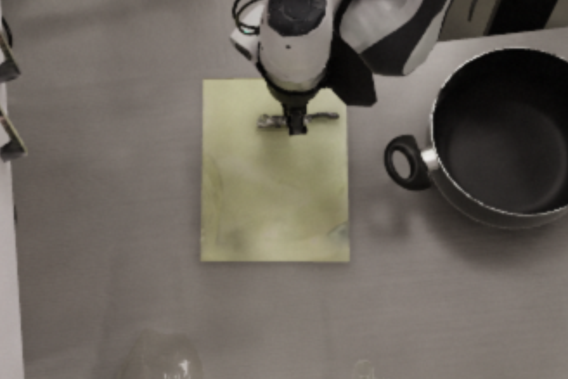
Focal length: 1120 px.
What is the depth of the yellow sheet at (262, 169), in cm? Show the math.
Physical size: about 21.0 cm
Endpoints: (203, 169), (348, 169)
Size in the image = 348 - 203 = 145 px
Depth = focal length * physical size / size in the image = 1120 * 21.0 / 145 = 162.2 cm
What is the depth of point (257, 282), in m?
1.578
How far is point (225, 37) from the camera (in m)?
1.683
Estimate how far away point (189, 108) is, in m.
1.655
